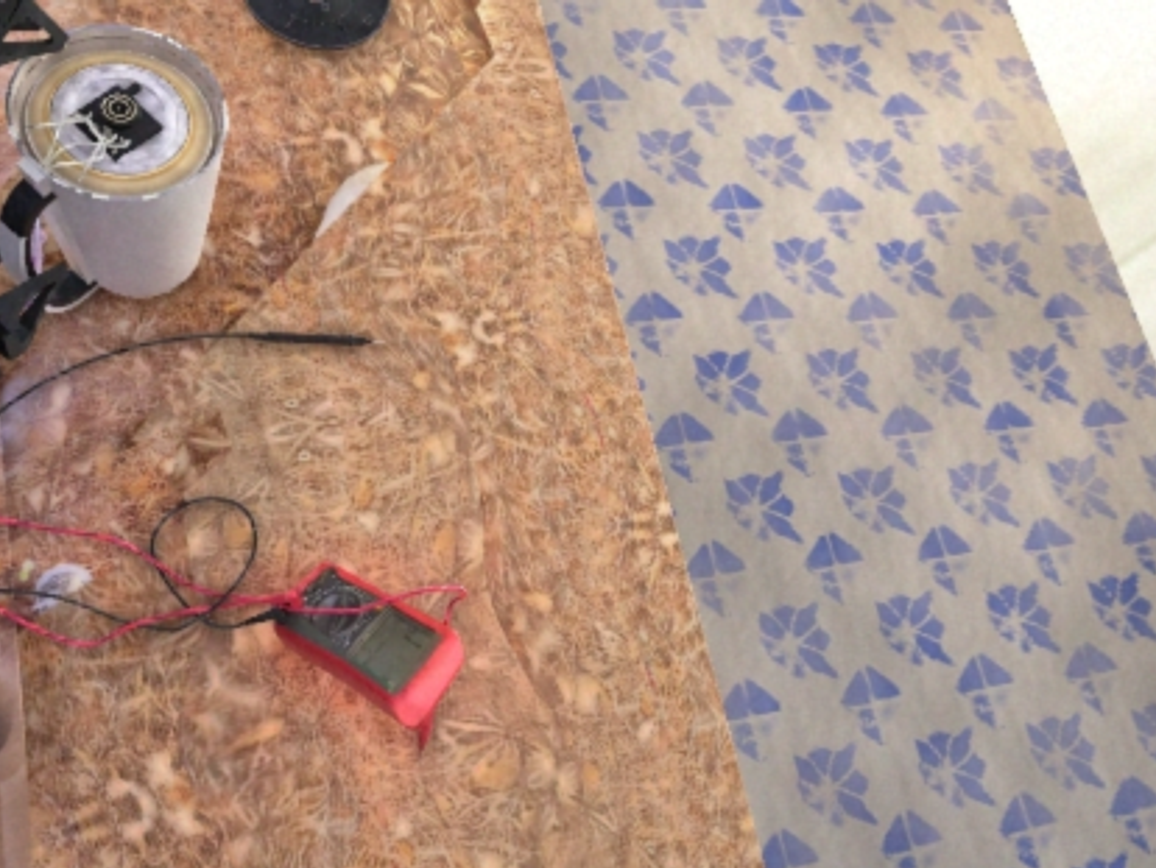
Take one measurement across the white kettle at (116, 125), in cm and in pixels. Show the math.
Physical span ≈ 22.2 cm
Endpoints: (105, 287), (123, 25)
Span in pixels = √((123 - 105)² + (287 - 25)²) = 263 px
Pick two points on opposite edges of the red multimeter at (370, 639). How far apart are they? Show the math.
Physical span ≈ 8.0 cm
Endpoints: (343, 681), (397, 600)
Span in pixels = √((397 - 343)² + (681 - 600)²) = 97 px
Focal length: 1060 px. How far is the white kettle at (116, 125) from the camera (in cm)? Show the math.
Depth = focal length × physical span / span in pixels = 1060 × 22.2 / 263 = 89.5 cm
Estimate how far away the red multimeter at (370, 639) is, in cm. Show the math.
Depth = focal length × physical span / span in pixels = 1060 × 8.0 / 97 = 87.4 cm
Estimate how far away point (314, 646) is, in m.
0.880
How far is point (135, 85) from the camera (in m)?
0.842
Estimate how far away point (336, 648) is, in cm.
87.0
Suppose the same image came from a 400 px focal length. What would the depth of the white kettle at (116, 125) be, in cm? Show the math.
Depth = focal length × physical span / span in pixels = 400 × 22.2 / 263 = 33.8 cm
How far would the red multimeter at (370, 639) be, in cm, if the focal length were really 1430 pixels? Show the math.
Depth = focal length × physical span / span in pixels = 1430 × 8.0 / 97 = 117.9 cm
